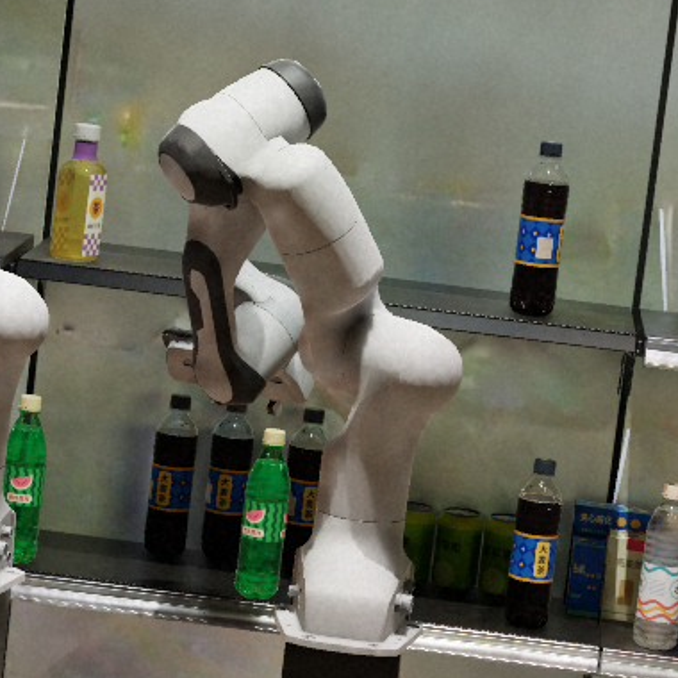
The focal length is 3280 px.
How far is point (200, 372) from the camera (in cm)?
418.9
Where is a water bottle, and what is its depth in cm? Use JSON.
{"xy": [671, 525], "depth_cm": 450.8}
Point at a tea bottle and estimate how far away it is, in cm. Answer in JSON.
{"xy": [82, 184], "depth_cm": 454.2}
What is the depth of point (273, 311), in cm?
420.3
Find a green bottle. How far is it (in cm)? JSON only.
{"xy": [263, 536], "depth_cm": 455.7}
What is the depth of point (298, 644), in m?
3.907
